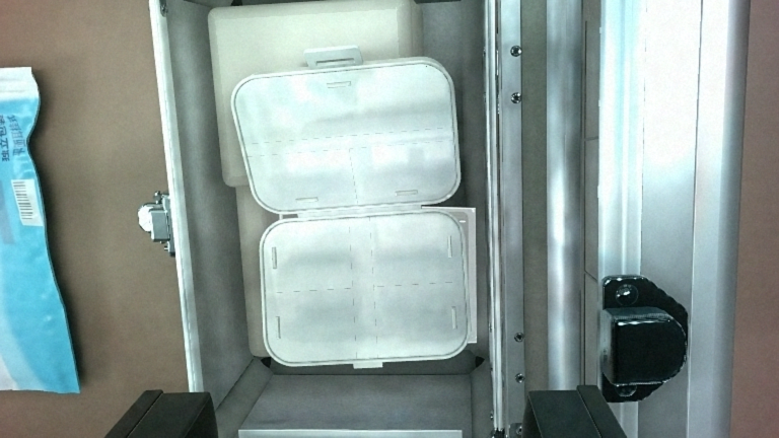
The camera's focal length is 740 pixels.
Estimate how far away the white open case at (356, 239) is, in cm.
37.0
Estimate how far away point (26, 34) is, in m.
0.47
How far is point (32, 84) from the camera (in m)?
0.46
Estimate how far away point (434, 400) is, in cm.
43.6
